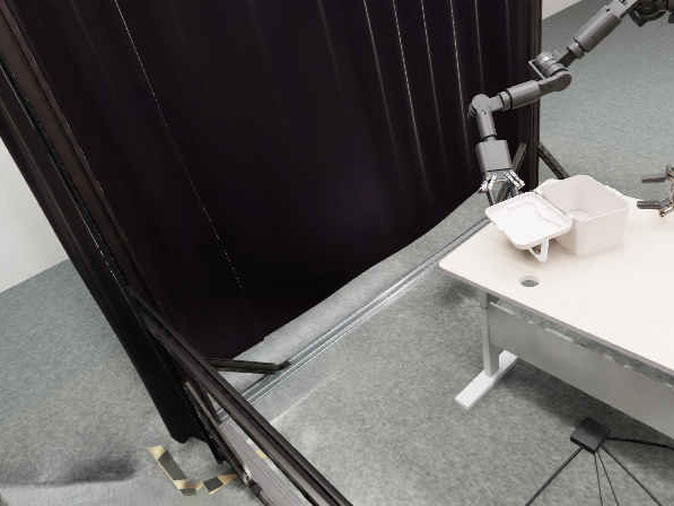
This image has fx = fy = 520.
Comparing the spot at column 276, row 281 with the spot at column 504, row 415, the object at greater depth is the spot at column 276, row 281.
The spot at column 436, row 158 lies at roughly 2.71 meters from the camera.
Between the spot at column 305, row 430 and the spot at column 314, row 118, the more distant from the lens is the spot at column 314, row 118.
The spot at column 504, row 415 lies at a distance from the spot at column 276, row 281 of about 1.09 meters.
Along the camera's viewing axis, the spot at column 268, row 69 is 1.98 meters out.
Looking through the camera, the spot at column 182, row 99 is about 1.82 meters away.
